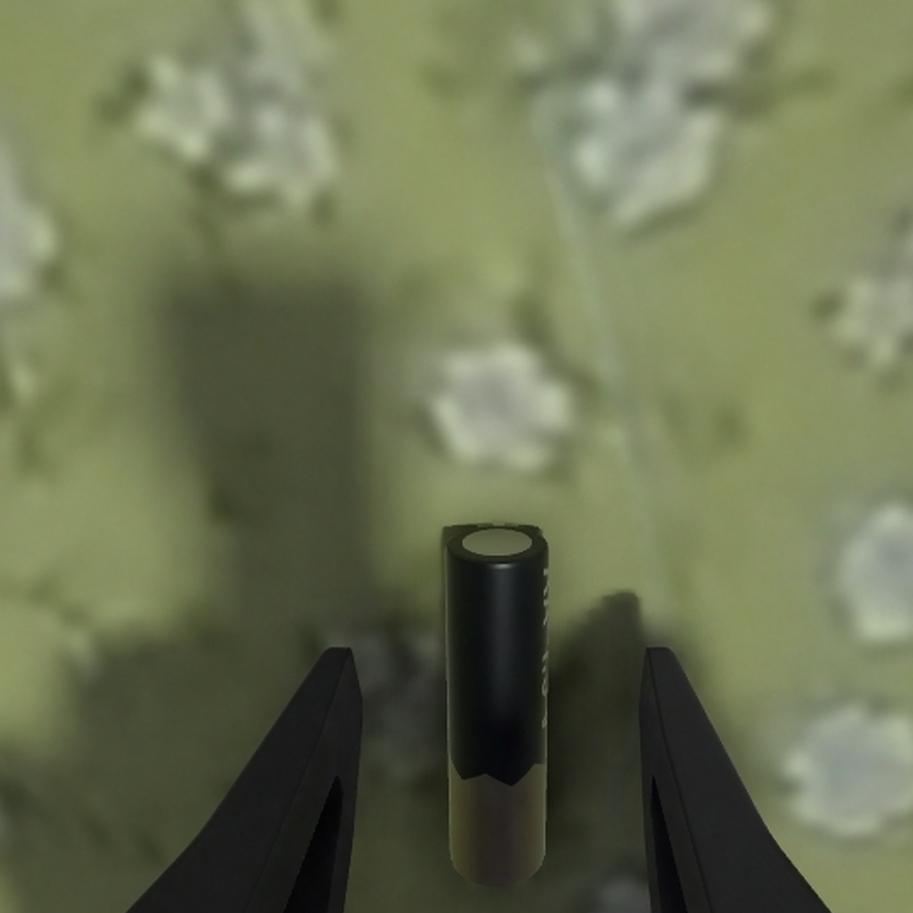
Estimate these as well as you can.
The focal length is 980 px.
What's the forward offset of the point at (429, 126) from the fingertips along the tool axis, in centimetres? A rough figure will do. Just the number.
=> 4
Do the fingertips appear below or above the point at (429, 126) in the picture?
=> below
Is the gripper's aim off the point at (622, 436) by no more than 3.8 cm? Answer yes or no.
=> yes
